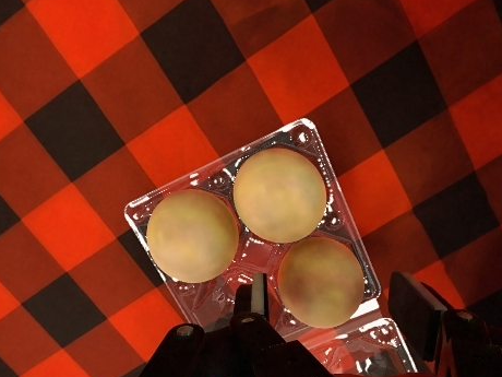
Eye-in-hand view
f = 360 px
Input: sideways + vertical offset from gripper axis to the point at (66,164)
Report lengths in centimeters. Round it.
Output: 14 cm to the left, 5 cm up
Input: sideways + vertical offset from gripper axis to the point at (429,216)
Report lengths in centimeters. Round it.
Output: 7 cm to the right, 2 cm up
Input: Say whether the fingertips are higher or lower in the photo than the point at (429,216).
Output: lower
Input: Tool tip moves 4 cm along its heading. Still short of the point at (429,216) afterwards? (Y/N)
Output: Y
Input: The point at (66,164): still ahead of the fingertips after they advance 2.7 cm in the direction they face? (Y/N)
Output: Y
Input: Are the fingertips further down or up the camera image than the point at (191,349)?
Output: up
